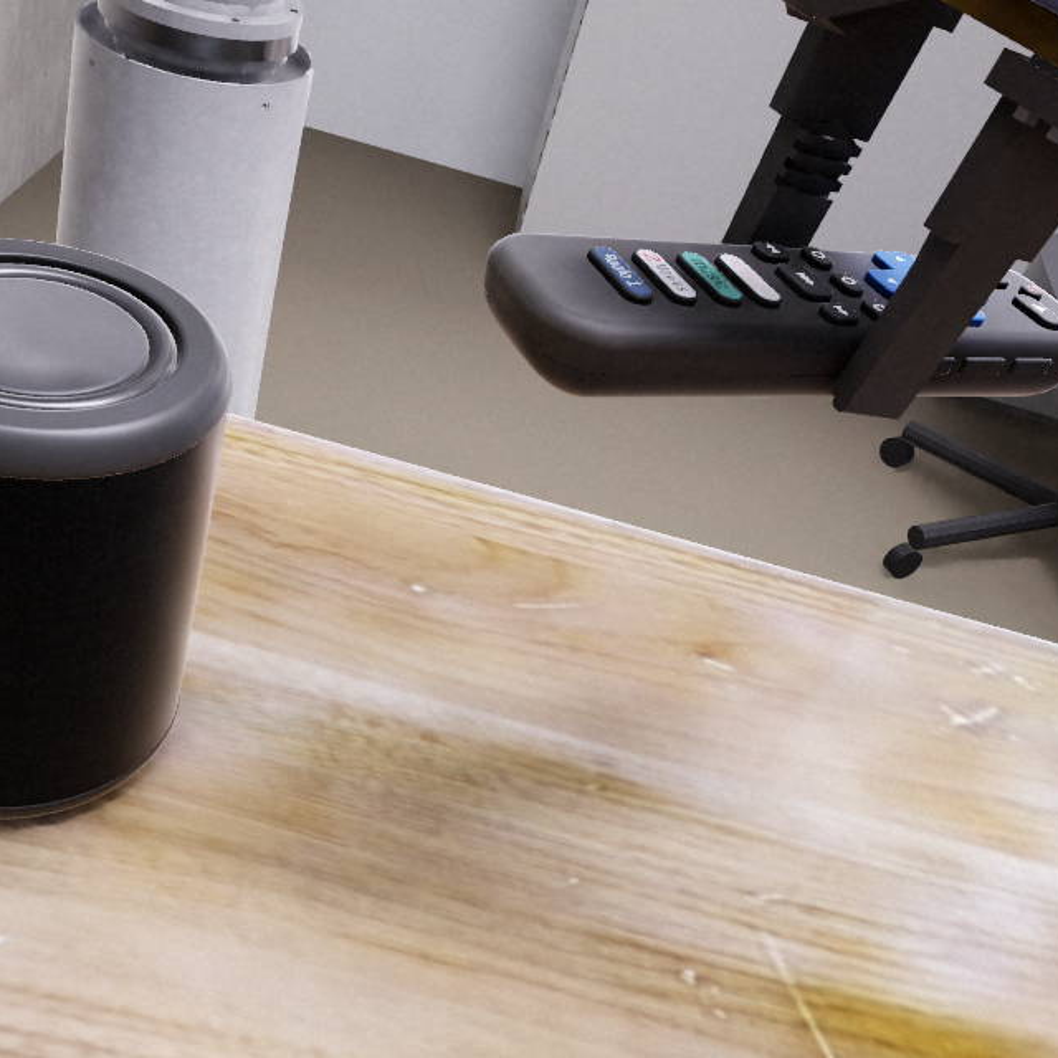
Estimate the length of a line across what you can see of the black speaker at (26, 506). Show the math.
Real size: about 12.3 cm
Edges: (15, 239), (39, 814)
Size in pixels = sqrt((39 - 15)^2 + (814 - 239)^2) = 576 px
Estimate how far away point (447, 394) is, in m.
2.224
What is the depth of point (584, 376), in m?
0.235
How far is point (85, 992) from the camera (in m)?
0.262
